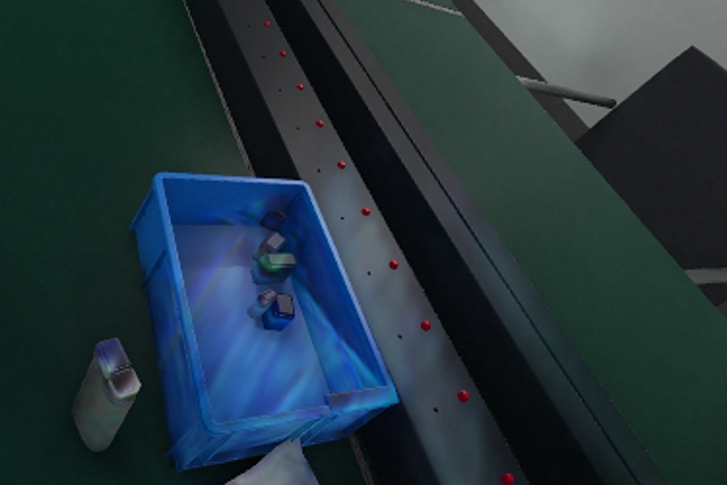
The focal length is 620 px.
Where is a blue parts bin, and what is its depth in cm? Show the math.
Position in the image: (311, 361)
Endpoints: (151, 325), (352, 285)
Span in pixels = sqrt((352 - 151)^2 + (325 - 285)^2) = 205 px
Actual span ≈ 13.8 cm
Distance from the camera = focal length * actual span / span in pixels = 620 * 13.8 / 205 = 41.7 cm
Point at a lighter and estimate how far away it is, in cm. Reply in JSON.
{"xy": [109, 387], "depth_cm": 31.2}
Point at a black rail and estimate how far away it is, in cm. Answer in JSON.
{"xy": [272, 109], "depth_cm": 56.6}
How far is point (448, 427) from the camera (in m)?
0.39
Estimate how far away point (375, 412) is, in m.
0.39
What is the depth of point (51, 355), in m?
0.37
